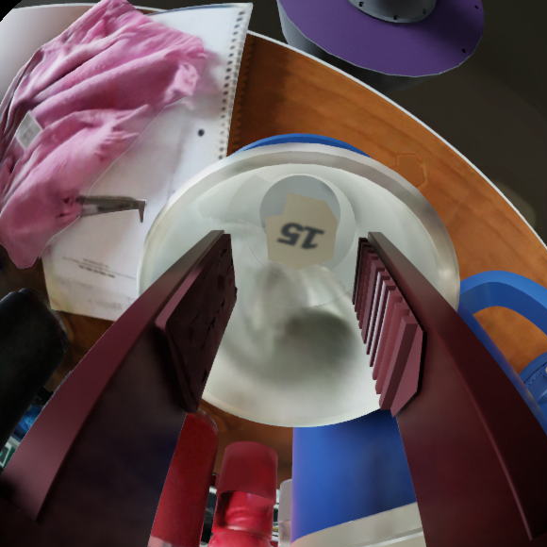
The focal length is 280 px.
Input: Before grasping the pink cloth at 56,97, what lateral and vertical alignment move is needed?
Output: left: 0.201 meters / up: 0.112 meters
Input: remaining TCP advance to the paper tag at 287,234?
Output: 0.036 meters
Input: Before grasping the point at 89,304, does the gripper need to go left? (Y/N)
Output: Y
Input: to point at the point at 217,61 how must the gripper move in left right and up down
Output: left: 0.060 meters / up: 0.106 meters
Input: In the gripper's frame of reference, is the point at 89,304 up or down from the jaws' axis, and how much?
Output: down: 0.099 meters
Input: For alignment with the point at 187,117, how should the TCP move across and up or down in its own frame?
Output: left: 0.084 meters / up: 0.064 meters
Input: How far should the hand move laterally to line up with the paper tag at 287,234?
Output: left: 0.004 meters
Input: Along the gripper's forward direction, how far do the fingertips have left to the pink cloth at 56,97?
Output: 0.119 meters
